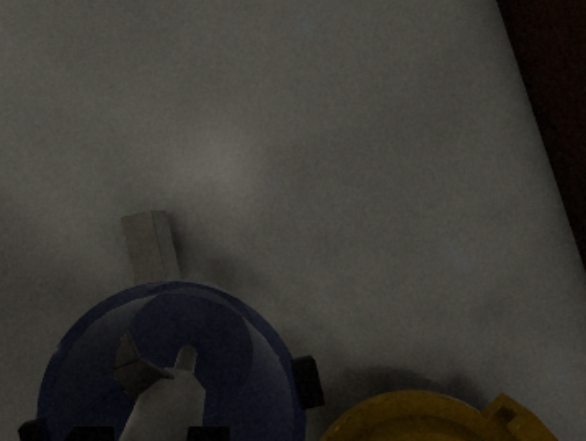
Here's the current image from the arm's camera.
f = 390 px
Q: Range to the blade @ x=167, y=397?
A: 75 millimeters
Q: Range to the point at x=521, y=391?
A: 167 millimeters
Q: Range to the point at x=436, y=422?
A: 128 millimeters
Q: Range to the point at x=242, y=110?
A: 141 millimeters
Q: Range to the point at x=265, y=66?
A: 142 millimeters
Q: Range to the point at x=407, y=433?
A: 123 millimeters
